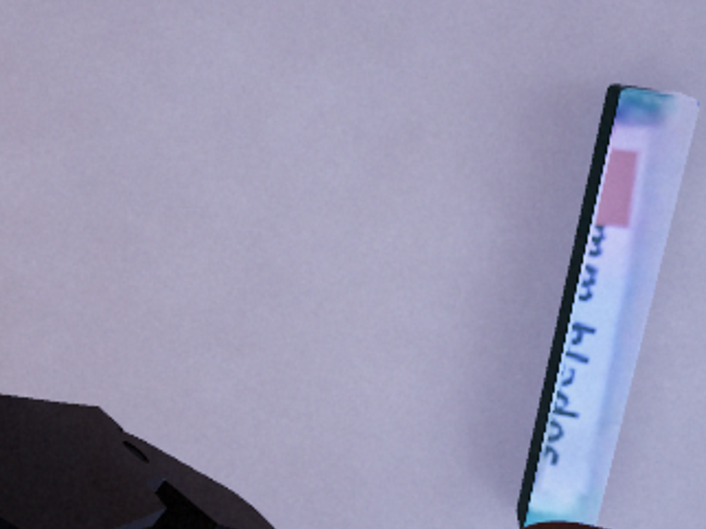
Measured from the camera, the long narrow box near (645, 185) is 17.5 centimeters away.
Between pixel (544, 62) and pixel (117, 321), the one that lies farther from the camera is pixel (117, 321).
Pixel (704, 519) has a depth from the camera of 21.7 centimeters.
